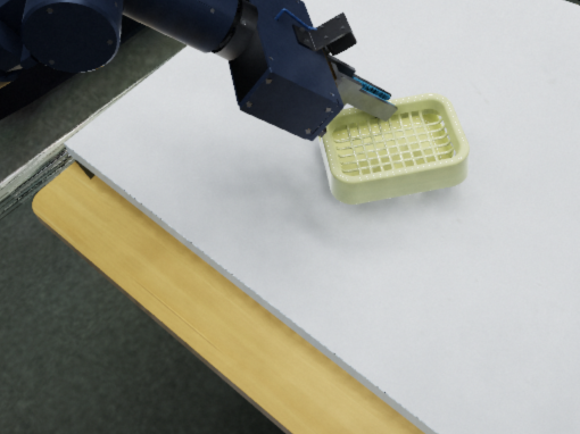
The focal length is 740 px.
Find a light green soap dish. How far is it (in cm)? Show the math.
Position in the image: (390, 185)
Edges: (324, 161), (465, 135)
Size in the image = √((465 − 324)² + (161 − 135)²) = 143 px
Actual size ≈ 12.5 cm
Depth = focal length × actual size ÷ size in the image = 740 × 12.5 ÷ 143 = 64.7 cm
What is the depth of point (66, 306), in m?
1.468
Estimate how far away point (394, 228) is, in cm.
68.2
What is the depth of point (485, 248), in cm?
65.2
